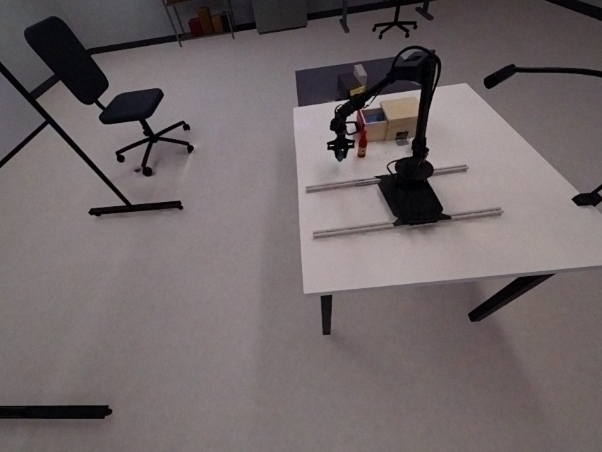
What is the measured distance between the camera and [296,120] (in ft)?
4.067

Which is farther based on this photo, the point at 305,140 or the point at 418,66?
the point at 305,140

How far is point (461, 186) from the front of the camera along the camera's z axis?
88.1cm

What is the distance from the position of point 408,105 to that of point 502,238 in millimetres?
615

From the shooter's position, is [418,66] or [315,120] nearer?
[418,66]

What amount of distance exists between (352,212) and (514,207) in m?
0.494

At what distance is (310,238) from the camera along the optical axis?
801 mm

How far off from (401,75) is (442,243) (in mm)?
471

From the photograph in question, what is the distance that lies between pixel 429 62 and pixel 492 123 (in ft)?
2.342

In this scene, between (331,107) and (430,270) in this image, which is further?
(331,107)

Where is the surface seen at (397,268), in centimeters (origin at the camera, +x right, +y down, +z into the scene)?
(27.3, 11.9, 71.6)

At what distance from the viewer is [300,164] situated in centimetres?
102.8

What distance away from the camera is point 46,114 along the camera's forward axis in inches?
50.96

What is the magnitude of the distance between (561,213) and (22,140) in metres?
2.241

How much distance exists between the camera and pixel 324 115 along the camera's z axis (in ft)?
4.076

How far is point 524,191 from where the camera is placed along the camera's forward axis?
84.8 cm

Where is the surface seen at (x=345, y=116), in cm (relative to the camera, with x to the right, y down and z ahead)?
(14.2, -35.3, 80.4)

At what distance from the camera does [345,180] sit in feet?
3.115

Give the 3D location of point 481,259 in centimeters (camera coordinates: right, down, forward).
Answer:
(50.0, 9.3, 71.3)

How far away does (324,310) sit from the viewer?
995mm

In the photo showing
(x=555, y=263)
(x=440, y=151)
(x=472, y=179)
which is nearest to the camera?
(x=555, y=263)

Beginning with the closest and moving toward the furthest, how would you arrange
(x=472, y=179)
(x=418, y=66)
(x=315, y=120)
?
(x=418, y=66), (x=472, y=179), (x=315, y=120)

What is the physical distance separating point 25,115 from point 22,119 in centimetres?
3.0
